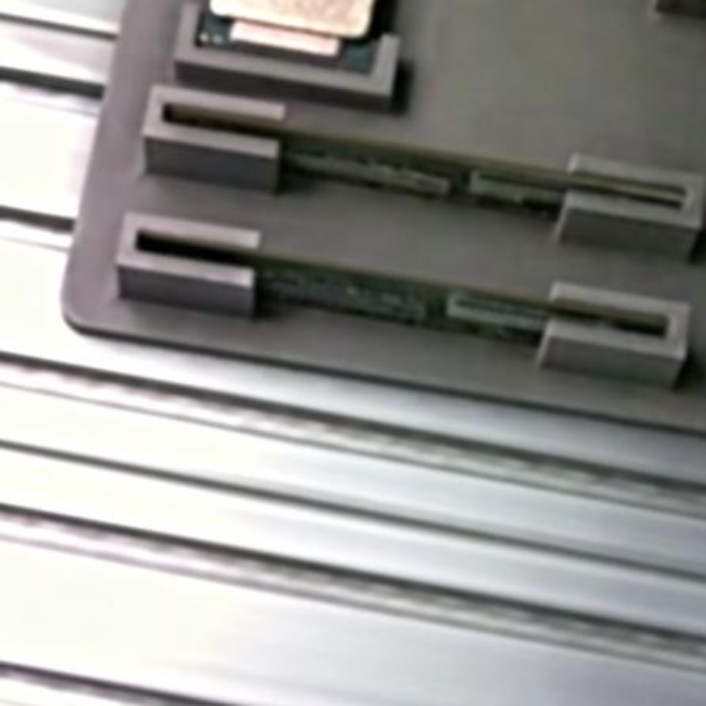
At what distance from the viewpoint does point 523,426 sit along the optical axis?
0.694 meters

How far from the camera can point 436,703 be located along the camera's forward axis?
0.668 m

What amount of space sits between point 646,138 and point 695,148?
1.3 cm

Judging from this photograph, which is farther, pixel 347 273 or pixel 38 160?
pixel 38 160

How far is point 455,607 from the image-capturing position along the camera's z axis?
0.689 metres

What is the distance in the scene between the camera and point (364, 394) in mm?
695

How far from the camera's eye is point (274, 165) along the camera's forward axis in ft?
2.255

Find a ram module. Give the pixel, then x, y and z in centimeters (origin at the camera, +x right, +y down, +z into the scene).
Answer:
(439, 176), at (2.2, -4.6, 69.2)

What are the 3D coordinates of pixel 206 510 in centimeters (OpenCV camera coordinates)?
(-3.7, 4.0, 68.2)

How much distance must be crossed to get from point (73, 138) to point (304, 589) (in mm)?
137

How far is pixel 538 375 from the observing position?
69.1cm

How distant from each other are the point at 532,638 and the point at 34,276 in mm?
161

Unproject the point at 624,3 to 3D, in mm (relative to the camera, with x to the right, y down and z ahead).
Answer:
(75, -96, 731)

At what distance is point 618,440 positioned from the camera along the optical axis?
0.694m

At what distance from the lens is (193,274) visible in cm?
67.1

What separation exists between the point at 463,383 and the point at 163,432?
78 mm
